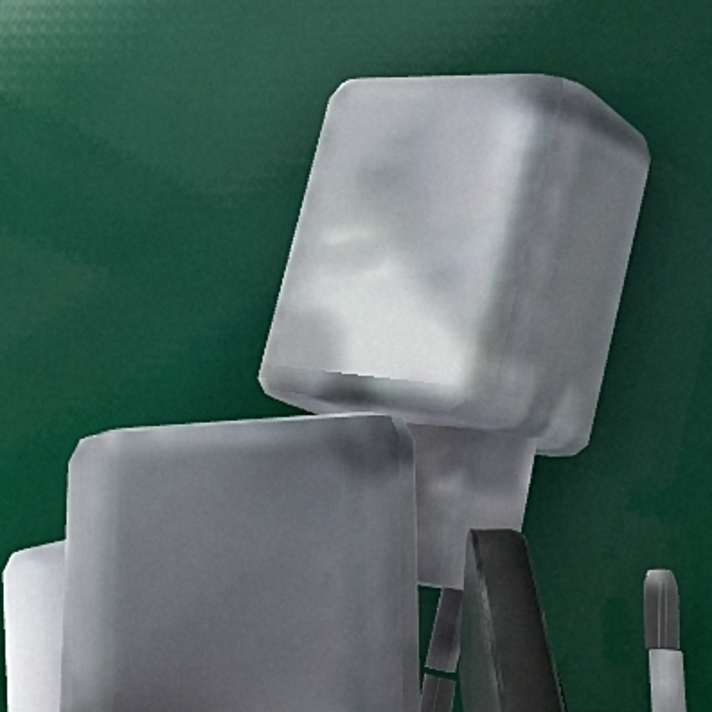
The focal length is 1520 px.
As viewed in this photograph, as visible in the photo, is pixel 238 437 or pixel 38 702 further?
pixel 38 702

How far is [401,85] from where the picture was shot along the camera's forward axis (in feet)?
0.642

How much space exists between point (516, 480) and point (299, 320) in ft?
0.112

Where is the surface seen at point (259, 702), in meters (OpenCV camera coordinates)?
(-0.010, 0.036, 0.160)

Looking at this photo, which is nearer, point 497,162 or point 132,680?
point 132,680

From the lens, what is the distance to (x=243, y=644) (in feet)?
0.529

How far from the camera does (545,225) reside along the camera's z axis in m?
0.183

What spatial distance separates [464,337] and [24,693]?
0.078 m

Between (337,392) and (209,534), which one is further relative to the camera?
(337,392)

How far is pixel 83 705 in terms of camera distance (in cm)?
16.1

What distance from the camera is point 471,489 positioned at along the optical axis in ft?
0.617

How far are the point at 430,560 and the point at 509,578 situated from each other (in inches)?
1.24

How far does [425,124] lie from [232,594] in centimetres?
6.6

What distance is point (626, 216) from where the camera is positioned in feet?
0.651

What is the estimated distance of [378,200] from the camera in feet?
0.634

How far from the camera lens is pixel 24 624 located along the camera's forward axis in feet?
0.682

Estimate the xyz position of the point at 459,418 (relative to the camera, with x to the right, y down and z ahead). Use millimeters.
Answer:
(12, 7, 183)

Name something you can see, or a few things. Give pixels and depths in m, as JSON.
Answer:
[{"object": "white charger", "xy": [277, 533], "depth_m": 0.163}]
